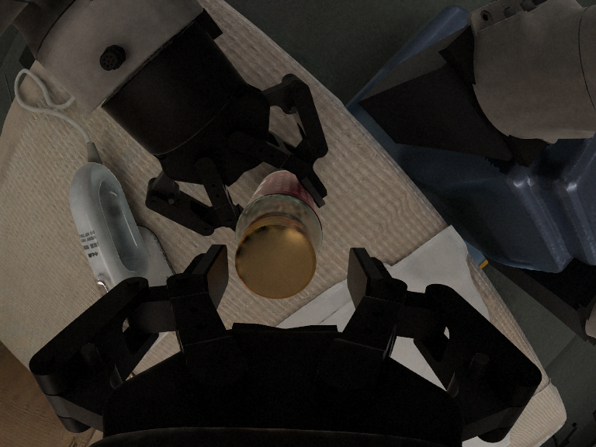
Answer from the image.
**Question:** In three-dimensional space, how far apart are the white power cord near (x=76, y=125) and the surface at (x=532, y=150) (inches)? A rough figure will do. Return JSON.
**Answer:** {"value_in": 20}

**Question:** Tell me the distance from the viewpoint to the white garment steamer near (x=116, y=240). Give it in inches. A rough figure will do. Return JSON.
**Answer:** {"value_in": 11}

**Question:** I'd like the distance from the camera to the white power cord near (x=76, y=125). Give it in inches. A rough figure will do. Return JSON.
**Answer:** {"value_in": 10}

**Question:** The surface at (x=174, y=262) closer than the surface at (x=453, y=25)? Return JSON.
**Answer:** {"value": true}

**Question:** Would the surface at (x=234, y=52) be farther from the viewpoint than the surface at (x=477, y=304)? Return JSON.
**Answer:** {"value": false}

